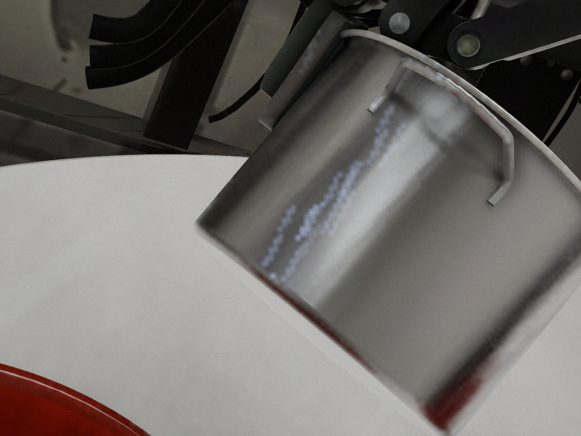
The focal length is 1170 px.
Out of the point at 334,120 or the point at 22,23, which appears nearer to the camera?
the point at 334,120

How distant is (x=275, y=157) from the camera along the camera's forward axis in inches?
11.56

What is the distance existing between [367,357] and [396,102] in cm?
6.1

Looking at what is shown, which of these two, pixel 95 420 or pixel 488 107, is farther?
pixel 95 420

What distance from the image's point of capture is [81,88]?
2008mm

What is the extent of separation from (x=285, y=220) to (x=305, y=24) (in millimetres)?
67

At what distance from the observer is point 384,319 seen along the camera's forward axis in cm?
27.1

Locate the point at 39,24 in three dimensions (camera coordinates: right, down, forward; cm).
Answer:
(-45.4, -35.0, 211.9)

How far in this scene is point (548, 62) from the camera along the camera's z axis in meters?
0.747

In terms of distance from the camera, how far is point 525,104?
2.510 ft

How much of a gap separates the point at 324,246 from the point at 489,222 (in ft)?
0.128

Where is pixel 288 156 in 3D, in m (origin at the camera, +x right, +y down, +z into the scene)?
(-0.001, -0.015, 0.290)

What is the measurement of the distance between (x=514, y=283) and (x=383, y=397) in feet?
0.201

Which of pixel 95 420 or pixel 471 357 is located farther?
pixel 95 420

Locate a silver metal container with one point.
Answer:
(361, 249)

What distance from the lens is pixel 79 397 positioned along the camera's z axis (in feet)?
0.999

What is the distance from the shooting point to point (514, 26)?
0.299m

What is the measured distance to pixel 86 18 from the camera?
7.247 feet
